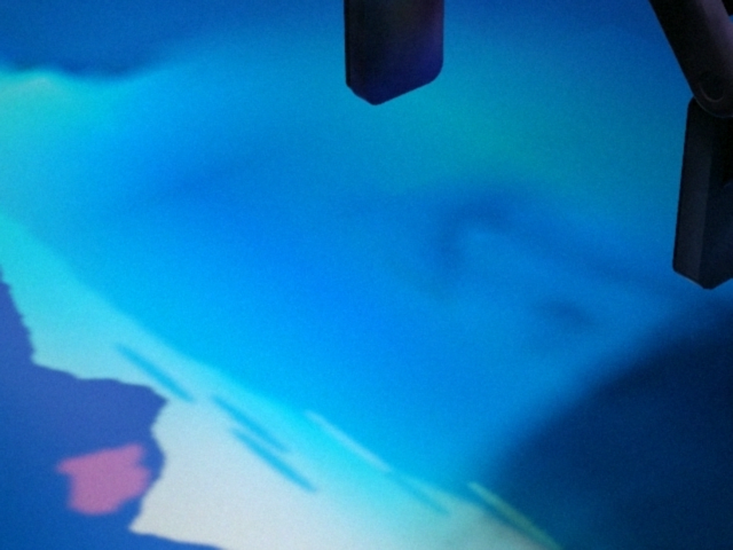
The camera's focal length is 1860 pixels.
* **farther item, pixel column 546, row 116 vs pixel column 198, row 319:** Pixel column 546, row 116
* **farther item, pixel column 419, row 262 vs pixel column 247, row 503:** Pixel column 419, row 262
* **farther item, pixel column 246, row 473 vs pixel column 379, row 166:** Pixel column 379, row 166
* **pixel column 274, row 312 range from camera:** 733 millimeters
* **pixel column 546, row 116 to pixel column 247, row 503 straight line:** 294 millimeters
